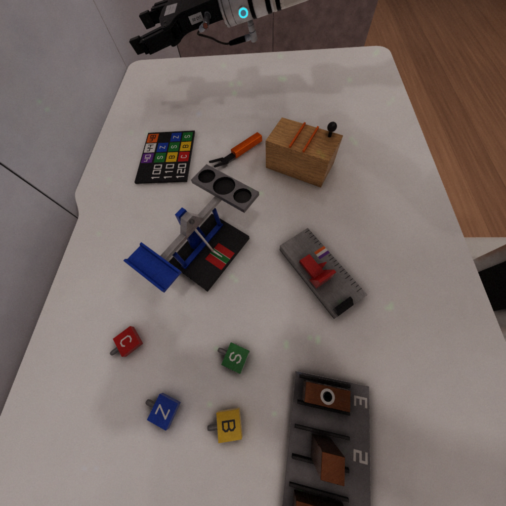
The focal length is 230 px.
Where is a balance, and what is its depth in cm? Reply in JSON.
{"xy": [203, 266], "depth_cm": 31.2}
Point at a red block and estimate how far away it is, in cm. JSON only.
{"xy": [126, 339], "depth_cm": 27.8}
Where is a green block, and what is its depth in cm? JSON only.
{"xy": [233, 361], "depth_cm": 26.0}
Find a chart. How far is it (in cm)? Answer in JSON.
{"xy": [166, 162], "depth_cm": 40.1}
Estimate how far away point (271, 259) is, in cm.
31.9
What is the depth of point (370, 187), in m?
0.359
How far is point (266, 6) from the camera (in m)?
0.317
